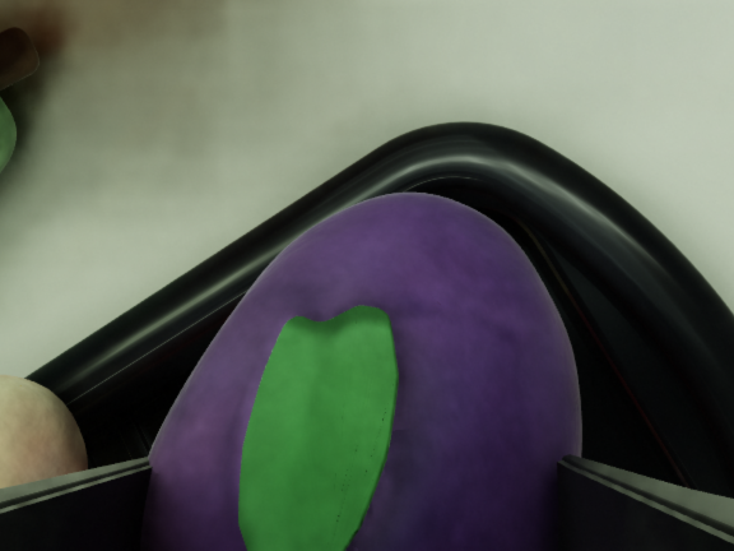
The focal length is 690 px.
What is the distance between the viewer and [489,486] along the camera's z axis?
0.08m

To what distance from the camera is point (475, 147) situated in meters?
0.15

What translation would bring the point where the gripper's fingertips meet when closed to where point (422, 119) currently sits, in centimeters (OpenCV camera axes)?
(1.5, -7.1, 8.0)

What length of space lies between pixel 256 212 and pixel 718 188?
0.12m

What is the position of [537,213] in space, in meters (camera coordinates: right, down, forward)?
(0.036, -0.013, 0.143)

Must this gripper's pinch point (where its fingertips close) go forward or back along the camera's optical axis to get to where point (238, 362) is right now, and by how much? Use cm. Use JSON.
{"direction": "back", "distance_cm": 1.8}

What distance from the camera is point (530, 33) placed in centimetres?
17.6

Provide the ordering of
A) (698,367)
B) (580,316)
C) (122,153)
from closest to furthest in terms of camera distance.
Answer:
1. (698,367)
2. (580,316)
3. (122,153)

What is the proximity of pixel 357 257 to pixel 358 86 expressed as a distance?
10.8 centimetres

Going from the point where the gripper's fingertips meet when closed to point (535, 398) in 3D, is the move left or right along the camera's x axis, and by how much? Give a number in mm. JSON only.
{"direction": "right", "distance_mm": 22}

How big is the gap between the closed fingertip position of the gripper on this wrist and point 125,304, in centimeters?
12.4

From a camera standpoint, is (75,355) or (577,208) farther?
(75,355)

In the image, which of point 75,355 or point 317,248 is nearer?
point 317,248

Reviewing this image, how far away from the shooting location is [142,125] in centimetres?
20.6

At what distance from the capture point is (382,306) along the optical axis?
85 mm

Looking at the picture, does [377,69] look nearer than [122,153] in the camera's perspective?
Yes

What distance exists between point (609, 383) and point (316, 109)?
105 mm

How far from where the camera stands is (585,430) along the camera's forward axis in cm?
16.5

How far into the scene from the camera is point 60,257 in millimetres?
211

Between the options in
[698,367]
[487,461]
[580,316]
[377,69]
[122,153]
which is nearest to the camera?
[487,461]

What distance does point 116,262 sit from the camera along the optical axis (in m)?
0.21

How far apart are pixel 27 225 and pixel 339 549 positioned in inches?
7.08

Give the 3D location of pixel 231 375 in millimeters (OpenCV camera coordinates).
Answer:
(-16, 12, 84)

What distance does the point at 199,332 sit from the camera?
0.17 m

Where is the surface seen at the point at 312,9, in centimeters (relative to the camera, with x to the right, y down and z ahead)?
(-1.5, -7.3, 19.3)

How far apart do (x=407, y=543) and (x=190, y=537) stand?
2.3 cm

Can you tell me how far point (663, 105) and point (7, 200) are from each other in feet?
0.62
